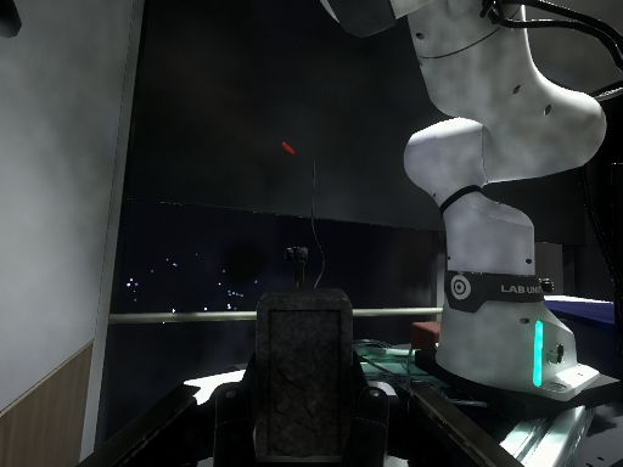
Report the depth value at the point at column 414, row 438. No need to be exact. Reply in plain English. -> Measured from the camera, the point at column 414, row 438 is 0.11 metres away.
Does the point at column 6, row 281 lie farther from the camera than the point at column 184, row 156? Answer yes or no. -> No.
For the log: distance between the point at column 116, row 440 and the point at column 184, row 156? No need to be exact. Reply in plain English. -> The actual distance between the point at column 116, row 440 and the point at column 184, row 156 is close to 1.16 metres.
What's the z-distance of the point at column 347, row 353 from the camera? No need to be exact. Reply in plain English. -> From the look of it, the point at column 347, row 353 is 0.14 metres from the camera.
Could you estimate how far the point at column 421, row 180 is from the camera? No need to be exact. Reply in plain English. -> Seen from the camera, the point at column 421, row 180 lies at a depth of 0.46 metres.
